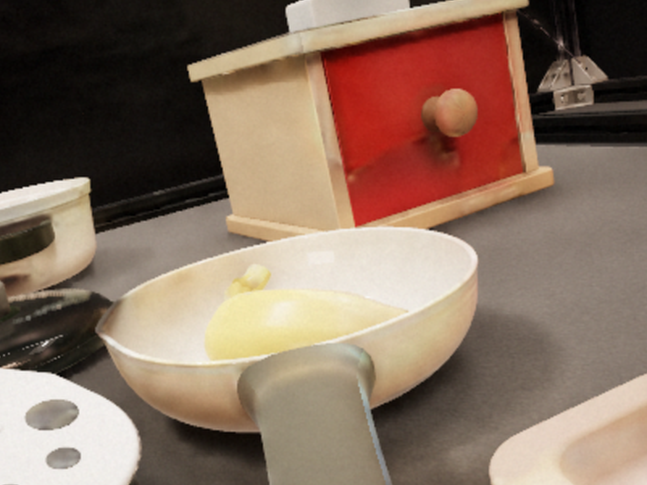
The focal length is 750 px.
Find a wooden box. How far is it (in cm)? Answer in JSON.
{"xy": [312, 131], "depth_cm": 36.9}
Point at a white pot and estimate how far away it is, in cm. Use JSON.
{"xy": [39, 227], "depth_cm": 40.7}
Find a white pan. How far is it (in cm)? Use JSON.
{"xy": [325, 419], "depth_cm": 12.7}
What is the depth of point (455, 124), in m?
0.371
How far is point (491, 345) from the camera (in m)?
0.232
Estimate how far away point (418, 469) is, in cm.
17.3
